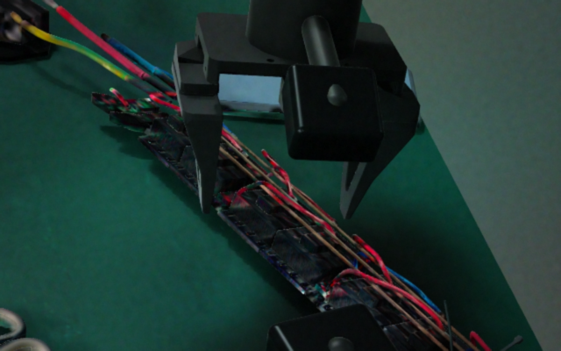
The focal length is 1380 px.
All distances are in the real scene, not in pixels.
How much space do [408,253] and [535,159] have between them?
1491mm

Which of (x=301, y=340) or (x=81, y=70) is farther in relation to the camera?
(x=81, y=70)

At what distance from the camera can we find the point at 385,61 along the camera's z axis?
70.2 cm

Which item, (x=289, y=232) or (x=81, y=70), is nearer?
(x=289, y=232)

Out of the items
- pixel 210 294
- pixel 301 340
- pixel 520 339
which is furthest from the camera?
pixel 210 294

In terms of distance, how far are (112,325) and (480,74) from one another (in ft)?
5.957

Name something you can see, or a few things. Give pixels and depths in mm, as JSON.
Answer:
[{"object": "black wiring assembly", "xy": [247, 196], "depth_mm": 870}]

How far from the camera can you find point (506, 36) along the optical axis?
2658mm

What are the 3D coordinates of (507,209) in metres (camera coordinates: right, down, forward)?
(0.366, 0.054, 2.214)

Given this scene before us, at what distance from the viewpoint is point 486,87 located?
8.209ft

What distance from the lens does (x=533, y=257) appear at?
2.123m

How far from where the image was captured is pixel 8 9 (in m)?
1.021

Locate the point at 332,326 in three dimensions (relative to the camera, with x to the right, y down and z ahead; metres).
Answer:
(0.019, 0.056, 0.513)

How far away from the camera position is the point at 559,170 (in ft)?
7.605

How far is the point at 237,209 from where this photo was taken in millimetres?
869

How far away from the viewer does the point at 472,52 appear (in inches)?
102.20

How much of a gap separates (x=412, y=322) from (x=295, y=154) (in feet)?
0.630

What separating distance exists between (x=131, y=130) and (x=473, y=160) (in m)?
1.419
